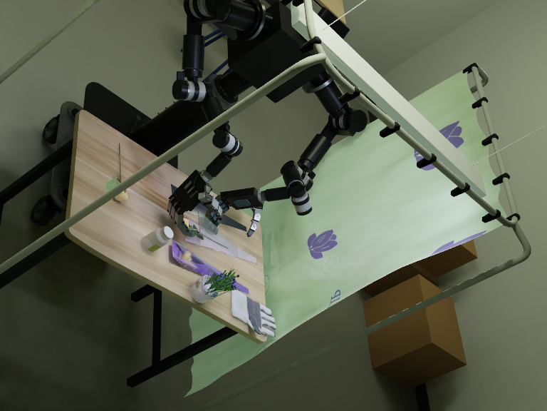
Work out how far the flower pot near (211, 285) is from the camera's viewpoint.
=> From the viewpoint of this photo, the flower pot near (211, 285) is 11.1ft away.
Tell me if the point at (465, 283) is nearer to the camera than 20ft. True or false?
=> True
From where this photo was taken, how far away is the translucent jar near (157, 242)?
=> From the lens, the translucent jar near (157, 242) is about 10.7ft away.
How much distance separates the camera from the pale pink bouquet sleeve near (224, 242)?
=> From where the picture was taken, the pale pink bouquet sleeve near (224, 242) is about 12.1ft away.
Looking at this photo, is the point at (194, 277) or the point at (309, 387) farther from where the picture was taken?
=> Between the point at (194, 277) and the point at (309, 387), the greater distance from the camera belongs to the point at (309, 387).
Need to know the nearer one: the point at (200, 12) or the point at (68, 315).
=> Of the point at (200, 12) and the point at (68, 315), nearest the camera position is the point at (200, 12).
